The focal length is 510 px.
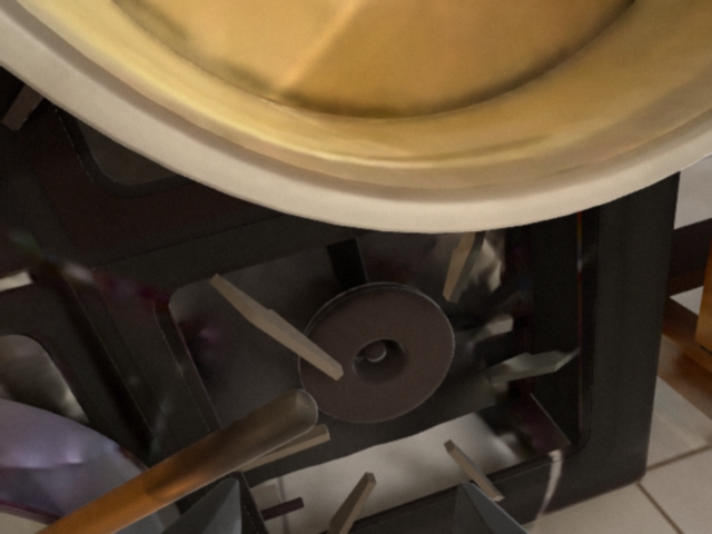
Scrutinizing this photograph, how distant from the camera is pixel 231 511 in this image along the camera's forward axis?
3.86 inches

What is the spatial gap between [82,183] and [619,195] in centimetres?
23.0

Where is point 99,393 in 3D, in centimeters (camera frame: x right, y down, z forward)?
(-15.0, 7.4, 29.9)

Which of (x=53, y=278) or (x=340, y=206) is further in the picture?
(x=53, y=278)

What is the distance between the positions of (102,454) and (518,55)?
11.29 inches

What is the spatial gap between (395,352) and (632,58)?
26.0 centimetres

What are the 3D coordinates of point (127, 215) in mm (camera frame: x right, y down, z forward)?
(-115, -26, 257)

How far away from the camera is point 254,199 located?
4.91 inches

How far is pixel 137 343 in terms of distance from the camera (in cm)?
28.9

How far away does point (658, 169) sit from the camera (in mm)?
148

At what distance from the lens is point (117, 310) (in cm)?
27.8

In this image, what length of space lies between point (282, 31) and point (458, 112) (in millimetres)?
79

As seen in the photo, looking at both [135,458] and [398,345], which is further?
[398,345]

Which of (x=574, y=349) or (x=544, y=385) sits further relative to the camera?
(x=544, y=385)

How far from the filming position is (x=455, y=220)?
140mm

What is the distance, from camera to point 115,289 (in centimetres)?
27.3

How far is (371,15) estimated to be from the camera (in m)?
0.192

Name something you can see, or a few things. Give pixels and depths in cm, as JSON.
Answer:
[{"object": "wooden spoon", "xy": [152, 493], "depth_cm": 19.3}]
